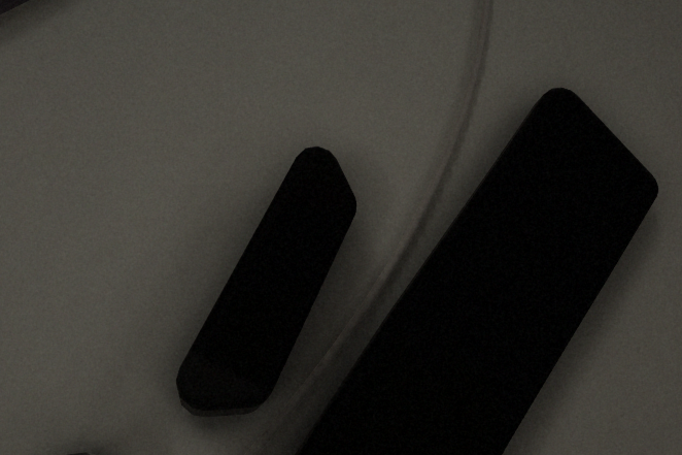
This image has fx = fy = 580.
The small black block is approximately 0.02 meters in width.
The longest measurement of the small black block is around 0.07 meters.
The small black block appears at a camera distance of 0.13 meters.
